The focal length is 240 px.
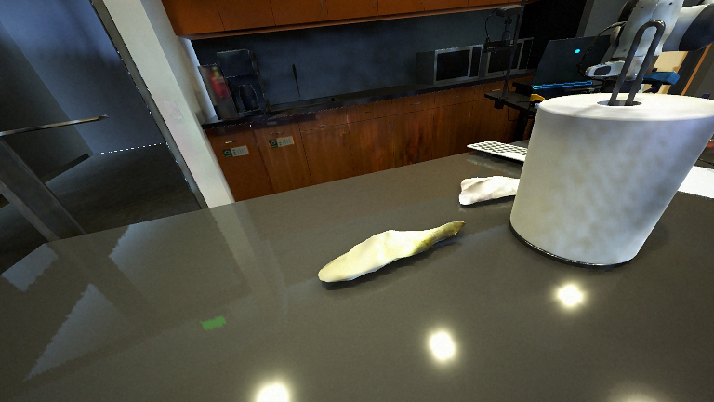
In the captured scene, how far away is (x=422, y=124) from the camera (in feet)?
7.928

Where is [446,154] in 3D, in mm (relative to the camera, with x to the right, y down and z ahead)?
(1010, -528, 2661)

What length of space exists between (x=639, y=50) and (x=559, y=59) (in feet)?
4.297

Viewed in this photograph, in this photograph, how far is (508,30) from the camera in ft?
3.766

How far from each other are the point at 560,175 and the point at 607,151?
2.11 inches

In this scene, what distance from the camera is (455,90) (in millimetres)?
2337

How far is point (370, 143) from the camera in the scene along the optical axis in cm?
237.2

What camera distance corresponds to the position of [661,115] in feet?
0.820

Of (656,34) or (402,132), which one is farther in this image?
(402,132)

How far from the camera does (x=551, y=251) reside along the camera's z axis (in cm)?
36.7

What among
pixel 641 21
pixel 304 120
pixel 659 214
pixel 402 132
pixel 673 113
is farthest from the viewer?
pixel 402 132

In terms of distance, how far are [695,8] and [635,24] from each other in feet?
0.440

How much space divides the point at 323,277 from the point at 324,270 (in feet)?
0.051

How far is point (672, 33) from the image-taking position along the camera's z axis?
0.597 metres

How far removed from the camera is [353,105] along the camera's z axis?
215.8 cm

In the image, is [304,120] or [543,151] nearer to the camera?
[543,151]

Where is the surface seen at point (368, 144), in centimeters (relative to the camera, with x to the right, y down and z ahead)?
(11.7, -56.4, 237.2)
